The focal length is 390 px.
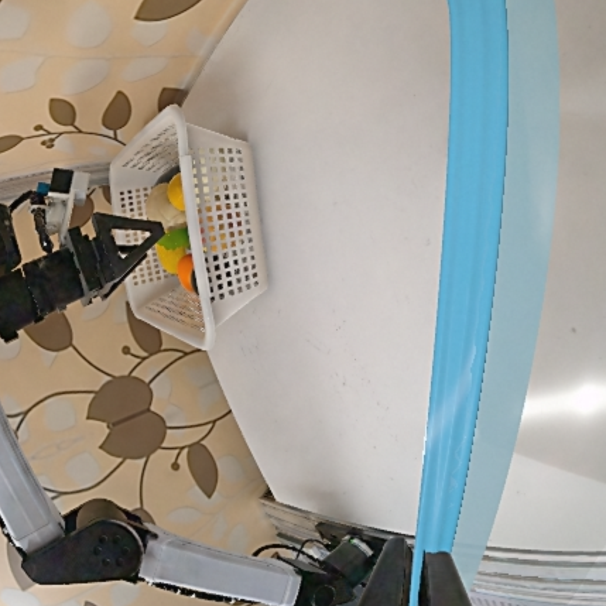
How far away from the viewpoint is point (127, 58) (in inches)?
18.09

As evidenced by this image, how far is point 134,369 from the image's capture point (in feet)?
2.268

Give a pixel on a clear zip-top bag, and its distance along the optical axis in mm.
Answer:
[589,469], 61 mm

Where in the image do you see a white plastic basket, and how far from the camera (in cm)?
(136, 177), 61.1 cm

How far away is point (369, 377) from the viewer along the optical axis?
0.388 meters

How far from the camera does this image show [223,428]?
2.484 ft

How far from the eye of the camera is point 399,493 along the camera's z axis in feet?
1.333

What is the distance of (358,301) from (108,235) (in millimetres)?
253

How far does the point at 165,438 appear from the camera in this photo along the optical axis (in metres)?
0.687

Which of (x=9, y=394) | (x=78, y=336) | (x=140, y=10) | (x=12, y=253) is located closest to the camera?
(x=12, y=253)

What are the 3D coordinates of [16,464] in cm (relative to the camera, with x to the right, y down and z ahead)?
(-27.6, 14.6, 28.1)

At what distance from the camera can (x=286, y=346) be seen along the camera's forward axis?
49.0 cm

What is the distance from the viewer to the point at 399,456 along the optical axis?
1.272 feet

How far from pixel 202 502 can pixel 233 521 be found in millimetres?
78

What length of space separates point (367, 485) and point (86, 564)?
1.100 ft

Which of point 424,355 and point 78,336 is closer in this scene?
point 424,355

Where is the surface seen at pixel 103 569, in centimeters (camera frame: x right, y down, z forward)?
(-20.2, 24.4, 28.0)

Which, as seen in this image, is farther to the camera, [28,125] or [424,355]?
[28,125]

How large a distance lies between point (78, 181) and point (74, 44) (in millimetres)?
213
